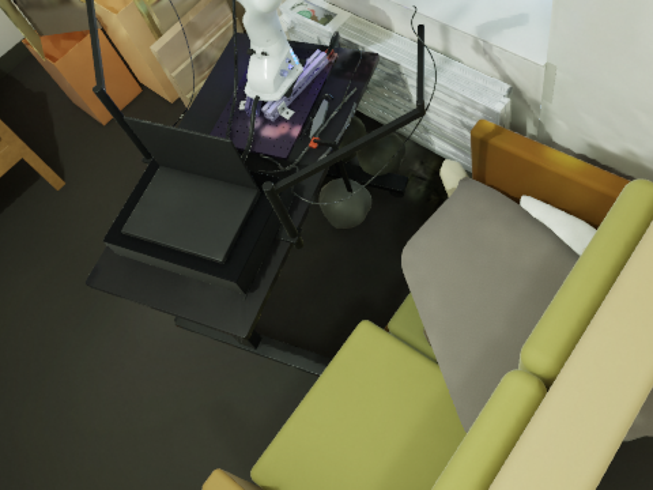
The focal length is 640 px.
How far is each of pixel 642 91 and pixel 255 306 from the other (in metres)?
1.260

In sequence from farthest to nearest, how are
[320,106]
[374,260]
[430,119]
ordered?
[374,260], [430,119], [320,106]

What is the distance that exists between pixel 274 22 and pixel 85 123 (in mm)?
1849

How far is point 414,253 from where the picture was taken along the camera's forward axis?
203.2cm

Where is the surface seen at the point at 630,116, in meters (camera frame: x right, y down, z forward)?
(0.913, -0.386, 1.892)

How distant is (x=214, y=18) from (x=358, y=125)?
0.846 meters

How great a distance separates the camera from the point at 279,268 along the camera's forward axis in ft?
6.146

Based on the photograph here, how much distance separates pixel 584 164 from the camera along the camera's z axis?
187.0 cm

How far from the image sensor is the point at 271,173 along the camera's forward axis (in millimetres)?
2033

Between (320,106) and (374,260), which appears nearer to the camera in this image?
(320,106)

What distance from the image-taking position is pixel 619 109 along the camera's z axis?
6.244ft

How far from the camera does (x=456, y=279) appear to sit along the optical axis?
1.949 meters

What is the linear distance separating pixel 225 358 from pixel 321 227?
2.267ft

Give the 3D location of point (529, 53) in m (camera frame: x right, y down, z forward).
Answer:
(0.642, -0.603, 1.995)

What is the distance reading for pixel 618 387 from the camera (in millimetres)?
1313

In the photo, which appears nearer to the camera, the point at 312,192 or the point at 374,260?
the point at 312,192

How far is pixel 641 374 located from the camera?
51.75 inches

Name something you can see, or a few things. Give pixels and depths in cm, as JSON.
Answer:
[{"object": "laptop", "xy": [180, 198], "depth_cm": 192.9}, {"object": "picture card", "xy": [327, 17], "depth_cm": 251.8}]
